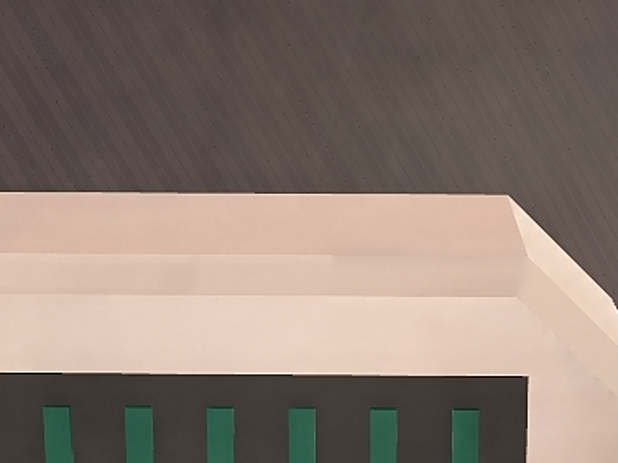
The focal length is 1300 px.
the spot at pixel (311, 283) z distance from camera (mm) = 79
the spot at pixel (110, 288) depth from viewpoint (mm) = 80
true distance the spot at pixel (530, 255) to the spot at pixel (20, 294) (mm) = 31
